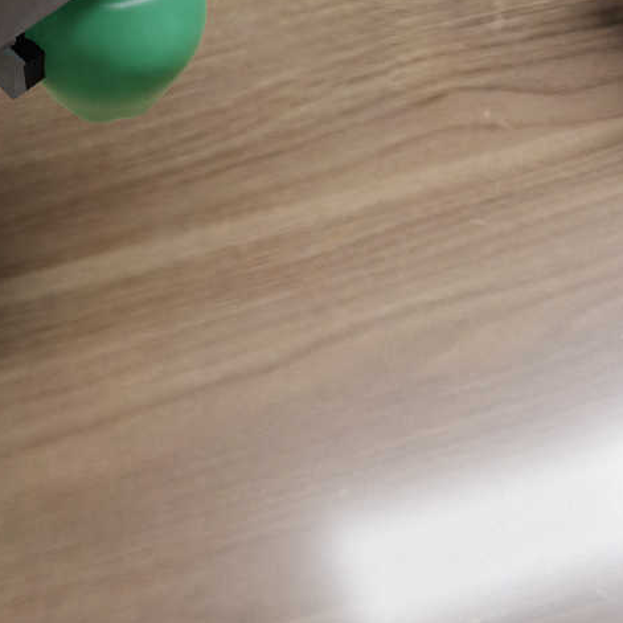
What's the camera depth reading for the surface at x=322, y=607 (cm)? -> 66.9
how far away is the surface at x=266, y=511 from the camera in this shot
(Unit: cm) -> 68.5
Less than 100 cm between the lens and the surface at x=617, y=361? -> yep
